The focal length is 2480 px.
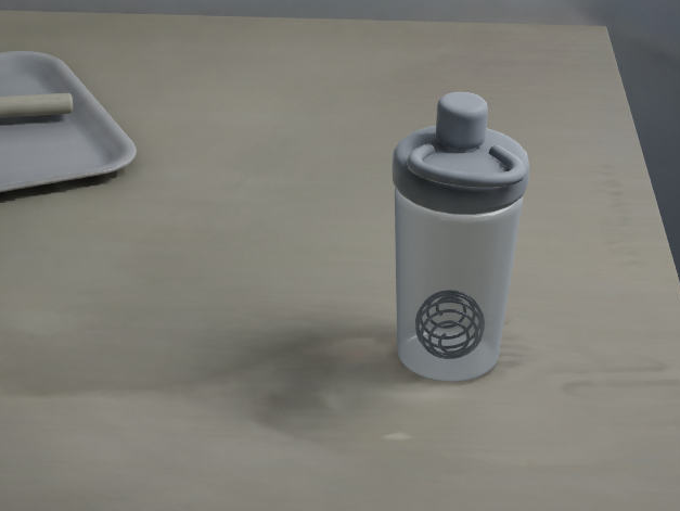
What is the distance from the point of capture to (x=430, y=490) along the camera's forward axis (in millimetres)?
1306

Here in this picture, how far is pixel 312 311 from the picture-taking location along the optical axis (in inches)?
57.66

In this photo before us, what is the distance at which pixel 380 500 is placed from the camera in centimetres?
129.7

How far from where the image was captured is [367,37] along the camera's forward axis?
1.815 metres

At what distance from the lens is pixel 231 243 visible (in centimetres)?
153.4

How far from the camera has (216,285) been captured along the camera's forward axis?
4.880 ft

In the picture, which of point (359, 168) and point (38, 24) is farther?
point (38, 24)

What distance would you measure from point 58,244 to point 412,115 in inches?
11.79

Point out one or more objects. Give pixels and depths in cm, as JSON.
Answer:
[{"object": "clear shaker bottle", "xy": [454, 336], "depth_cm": 138.1}]

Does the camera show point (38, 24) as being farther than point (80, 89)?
Yes

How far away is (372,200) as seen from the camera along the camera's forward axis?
1592 millimetres

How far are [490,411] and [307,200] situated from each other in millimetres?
266

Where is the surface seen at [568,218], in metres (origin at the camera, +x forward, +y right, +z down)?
(1.579, 0.146, -0.024)

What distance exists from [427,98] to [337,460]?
18.14 inches

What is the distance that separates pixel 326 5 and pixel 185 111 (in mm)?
193

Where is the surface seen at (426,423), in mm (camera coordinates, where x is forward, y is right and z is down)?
(1363, 48, 93)

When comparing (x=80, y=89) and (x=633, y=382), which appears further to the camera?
(x=80, y=89)

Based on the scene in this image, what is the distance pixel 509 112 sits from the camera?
171.3 cm
